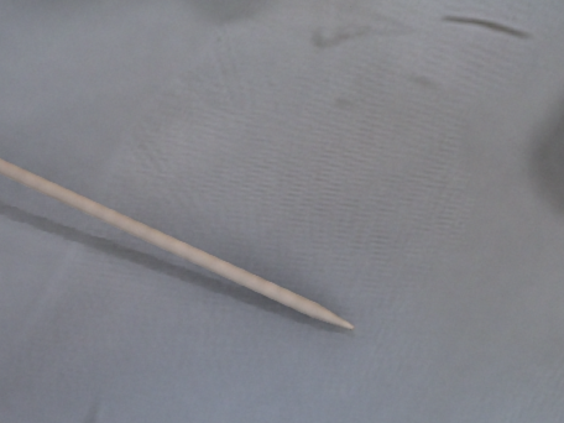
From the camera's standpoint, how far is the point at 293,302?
63.6 cm

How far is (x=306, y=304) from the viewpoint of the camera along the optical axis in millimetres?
635

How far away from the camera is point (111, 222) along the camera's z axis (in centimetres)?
65.4

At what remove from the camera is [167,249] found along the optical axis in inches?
25.54

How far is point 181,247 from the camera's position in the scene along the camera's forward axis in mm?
647

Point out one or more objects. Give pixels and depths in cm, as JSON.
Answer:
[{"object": "wooden stick", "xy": [202, 257], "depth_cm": 64.5}]

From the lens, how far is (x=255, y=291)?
64.1cm
